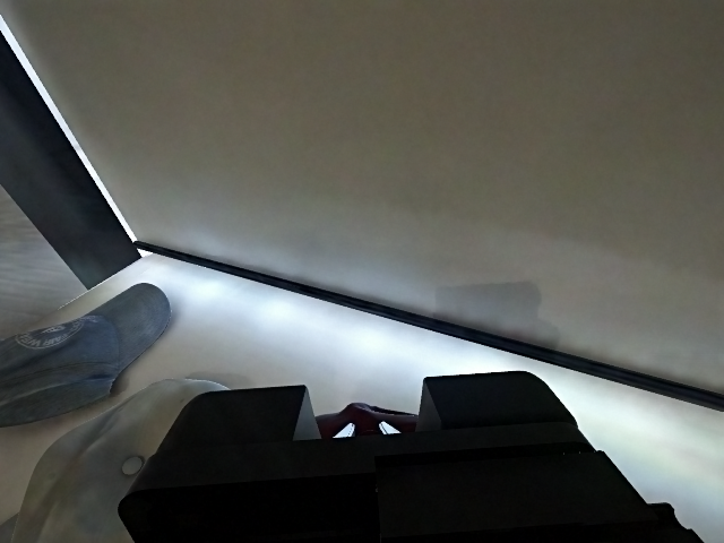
How much more forward travel do the fingers need to be level with the blue grey cap at (62, 364) in millimeters? Reply in plain English. -> About 202 millimetres, forward only.
distance left right from fingers to the blue grey cap at (62, 364) in millimeters? Reply in plain English. -> Roughly 354 millimetres to the left for the blue grey cap at (62, 364).
